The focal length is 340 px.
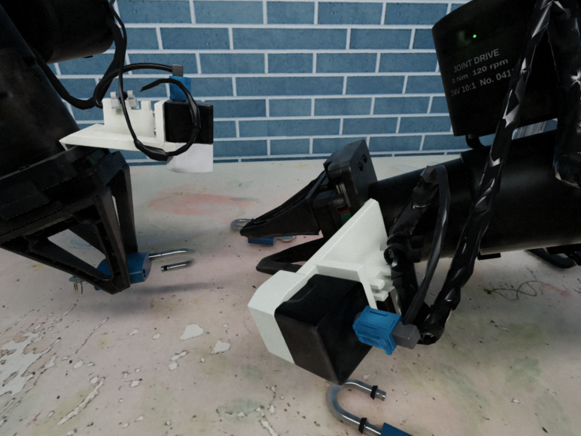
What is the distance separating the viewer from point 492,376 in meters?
0.28

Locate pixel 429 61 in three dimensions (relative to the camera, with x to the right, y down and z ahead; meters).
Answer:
(0.275, -0.310, 0.673)

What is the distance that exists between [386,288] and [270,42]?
57.2 cm

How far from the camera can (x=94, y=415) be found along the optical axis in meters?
0.25

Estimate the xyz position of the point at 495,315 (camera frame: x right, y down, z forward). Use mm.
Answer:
(206, 98, 341)

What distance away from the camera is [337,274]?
0.490 feet

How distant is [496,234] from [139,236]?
0.43m

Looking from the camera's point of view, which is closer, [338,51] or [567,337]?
[567,337]

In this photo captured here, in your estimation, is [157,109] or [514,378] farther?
[514,378]

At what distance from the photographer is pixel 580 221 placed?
15.8cm

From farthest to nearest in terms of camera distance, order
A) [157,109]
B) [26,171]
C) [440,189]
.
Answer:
[157,109] → [26,171] → [440,189]

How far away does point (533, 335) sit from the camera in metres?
0.32

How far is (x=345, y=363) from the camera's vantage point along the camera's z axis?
0.13m

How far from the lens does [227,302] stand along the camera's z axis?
14.01 inches

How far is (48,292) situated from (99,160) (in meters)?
0.23

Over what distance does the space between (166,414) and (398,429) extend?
0.17 metres

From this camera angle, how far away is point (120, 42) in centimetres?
25.8
